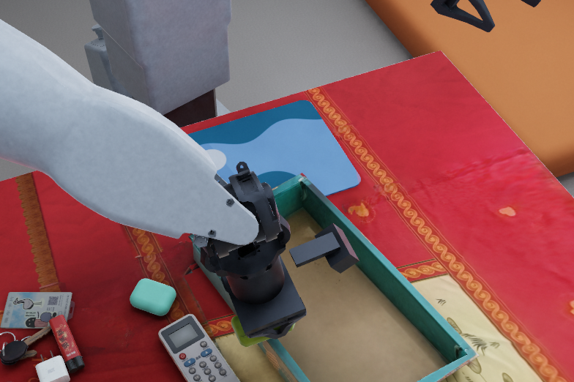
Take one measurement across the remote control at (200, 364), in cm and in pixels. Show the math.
Actual size ≈ 5.4 cm
Edge pixels: (183, 376), (220, 352)
Apparent size = √((220 - 183)² + (376 - 352)²) = 44 px
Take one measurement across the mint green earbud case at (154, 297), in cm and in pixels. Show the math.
Actual size ≈ 5.4 cm
Edge pixels: (134, 290), (172, 303)
Apparent size = √((172 - 134)² + (303 - 290)²) = 40 px
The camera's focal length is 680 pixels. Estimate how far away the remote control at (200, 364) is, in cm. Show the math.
Depth = focal length · actual size / apparent size = 680 · 5.4 / 44 = 83.5 cm
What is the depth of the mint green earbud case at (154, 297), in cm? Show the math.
Depth = focal length · actual size / apparent size = 680 · 5.4 / 40 = 91.8 cm
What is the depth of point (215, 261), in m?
0.65
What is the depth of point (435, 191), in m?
0.99
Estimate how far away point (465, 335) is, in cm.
85.1
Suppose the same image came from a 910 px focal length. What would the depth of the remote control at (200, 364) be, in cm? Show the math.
Depth = focal length · actual size / apparent size = 910 · 5.4 / 44 = 111.7 cm
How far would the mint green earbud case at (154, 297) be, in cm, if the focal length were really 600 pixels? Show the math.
Depth = focal length · actual size / apparent size = 600 · 5.4 / 40 = 81.0 cm
